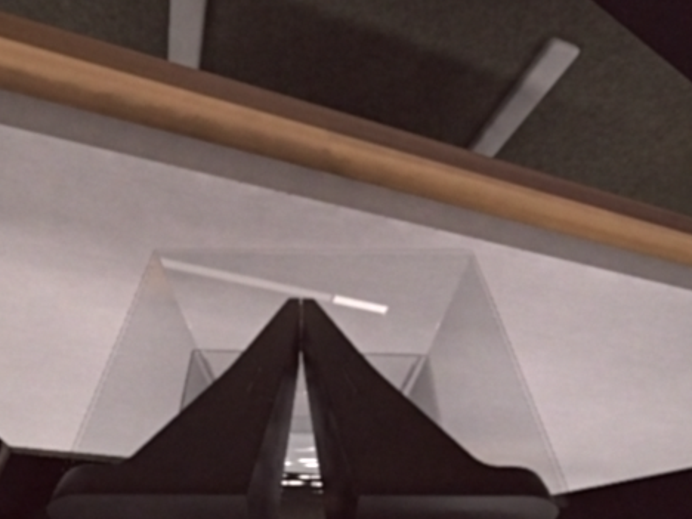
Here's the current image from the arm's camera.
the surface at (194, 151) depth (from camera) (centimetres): 14.9
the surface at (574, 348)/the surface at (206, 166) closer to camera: surface at (206, 166)
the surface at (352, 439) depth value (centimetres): 6.3
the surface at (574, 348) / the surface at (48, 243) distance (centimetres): 30.6
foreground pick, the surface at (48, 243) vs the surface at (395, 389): surface at (395, 389)
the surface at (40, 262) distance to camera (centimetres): 17.8
